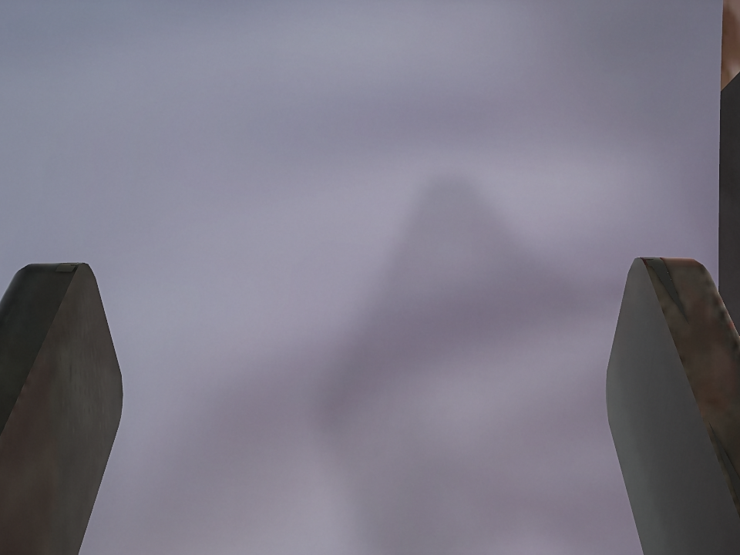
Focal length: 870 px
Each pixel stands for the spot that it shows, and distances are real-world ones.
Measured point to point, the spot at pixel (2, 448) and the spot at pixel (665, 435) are 2.2 in apart.
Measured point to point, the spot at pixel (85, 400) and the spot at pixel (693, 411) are 2.3 in apart.
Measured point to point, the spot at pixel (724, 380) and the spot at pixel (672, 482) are 0.4 in apart.
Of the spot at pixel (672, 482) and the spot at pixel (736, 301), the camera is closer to the spot at pixel (672, 482).
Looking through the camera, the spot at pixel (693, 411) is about 2.7 in away.
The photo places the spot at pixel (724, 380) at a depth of 2.8 in.
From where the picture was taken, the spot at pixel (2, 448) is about 2.7 in away.
